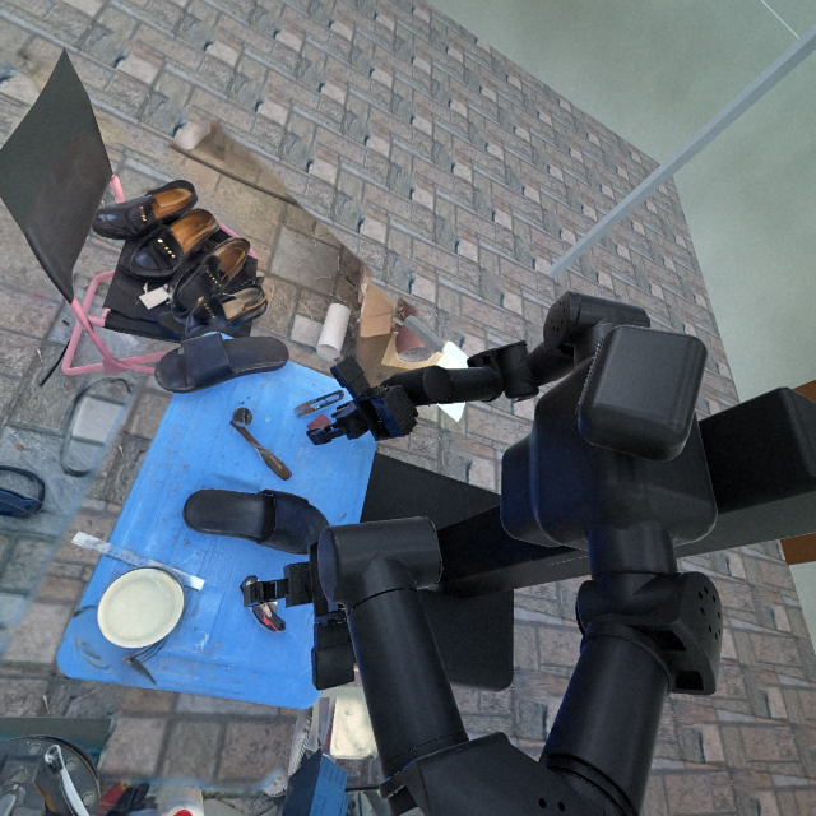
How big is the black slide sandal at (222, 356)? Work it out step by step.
Real size ≈ 28.1 cm
Edges: (154, 375), (282, 341)
Size in pixels = √((282 - 154)² + (375 - 341)²) = 132 px
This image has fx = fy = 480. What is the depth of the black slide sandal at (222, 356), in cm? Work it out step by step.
Distance = focal length · real size / size in pixels = 480 · 28.1 / 132 = 102.2 cm
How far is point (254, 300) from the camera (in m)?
1.313
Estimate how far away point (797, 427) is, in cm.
60.4
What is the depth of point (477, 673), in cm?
128.8
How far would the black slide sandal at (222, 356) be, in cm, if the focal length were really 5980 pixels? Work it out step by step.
Distance = focal length · real size / size in pixels = 5980 · 28.1 / 132 = 1273.0 cm
